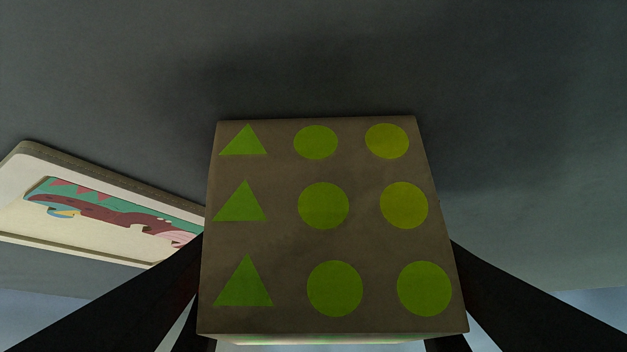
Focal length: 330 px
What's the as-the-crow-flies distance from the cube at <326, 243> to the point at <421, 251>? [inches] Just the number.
0.8
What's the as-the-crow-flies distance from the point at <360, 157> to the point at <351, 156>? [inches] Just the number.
0.1
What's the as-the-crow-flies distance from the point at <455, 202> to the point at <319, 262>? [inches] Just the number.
3.8
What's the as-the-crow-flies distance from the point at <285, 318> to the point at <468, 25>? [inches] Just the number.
2.8
